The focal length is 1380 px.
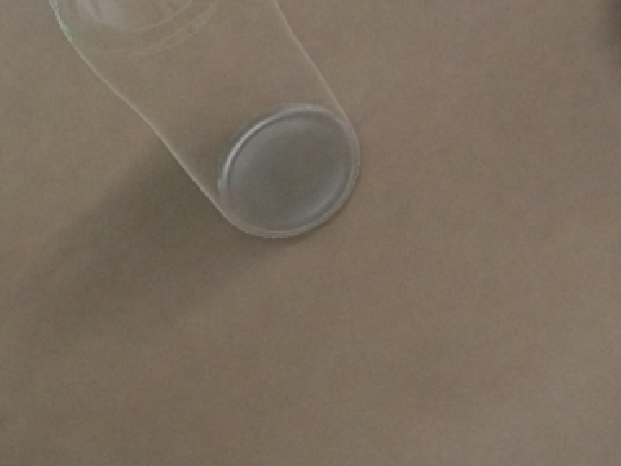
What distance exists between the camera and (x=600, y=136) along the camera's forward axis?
0.720 m

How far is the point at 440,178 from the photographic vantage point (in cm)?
74.1

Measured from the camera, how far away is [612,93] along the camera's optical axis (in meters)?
0.729

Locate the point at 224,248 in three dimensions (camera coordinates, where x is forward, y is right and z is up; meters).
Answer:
(0.766, -0.047, -0.008)

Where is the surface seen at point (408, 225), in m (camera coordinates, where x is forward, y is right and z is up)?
(0.735, 0.052, 0.004)

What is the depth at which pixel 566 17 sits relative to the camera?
759mm

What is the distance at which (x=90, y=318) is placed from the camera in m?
0.775

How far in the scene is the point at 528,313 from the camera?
27.21 inches

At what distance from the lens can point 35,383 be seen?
0.768 metres

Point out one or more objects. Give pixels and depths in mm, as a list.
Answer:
- clear bottle (217, 92): 624 mm

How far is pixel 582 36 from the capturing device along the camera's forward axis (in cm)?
75.0
